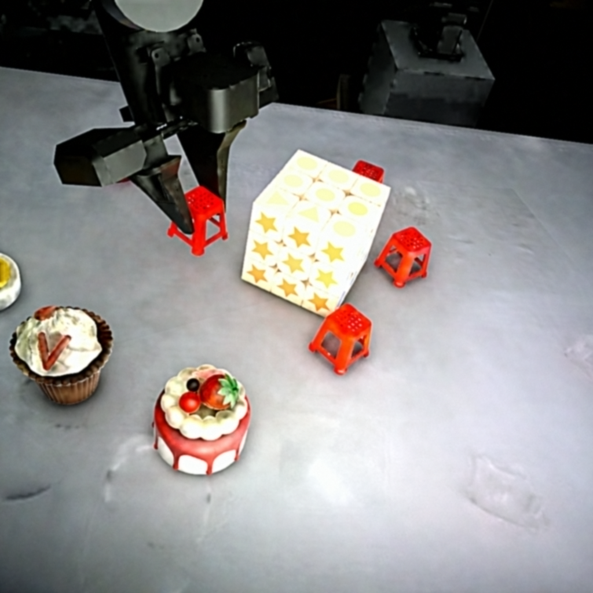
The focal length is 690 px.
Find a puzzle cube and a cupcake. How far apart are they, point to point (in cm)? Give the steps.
Puzzle cube: at (320, 240), depth ≈ 53.9 cm
Cupcake: at (55, 366), depth ≈ 44.8 cm
Difference across the image ≈ 19.7 cm
Depth difference = 53.9 - 44.8 = 9.1 cm
Total distance = sqrt(difference across the image^2 + depth difference^2) = sqrt(19.7^2 + 9.1^2) = 21.7 cm
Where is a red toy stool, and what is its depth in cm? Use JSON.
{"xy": [205, 196], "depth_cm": 56.1}
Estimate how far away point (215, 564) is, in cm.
43.6
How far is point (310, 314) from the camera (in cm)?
59.3
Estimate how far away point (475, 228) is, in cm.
71.2
